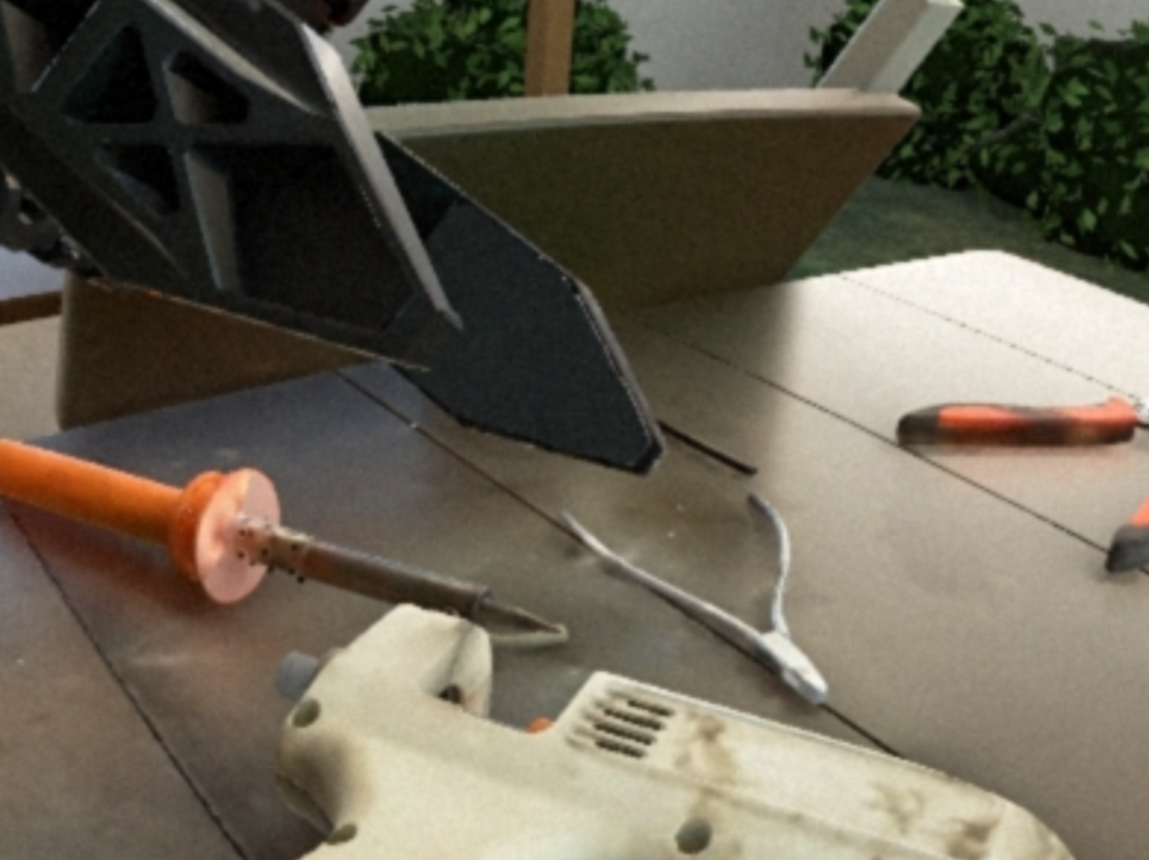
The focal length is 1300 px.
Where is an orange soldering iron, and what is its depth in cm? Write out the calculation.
Position in the image: (192, 522)
Opposite edges: (218, 600), (270, 481)
Size in the image = sqrt((270 - 218)^2 + (600 - 481)^2) = 130 px
Physical size: about 3.6 cm
Depth = focal length * physical size / size in the image = 1300 * 3.6 / 130 = 36.0 cm
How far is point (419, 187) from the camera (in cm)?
20.8
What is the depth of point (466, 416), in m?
0.197
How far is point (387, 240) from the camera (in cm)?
10.4
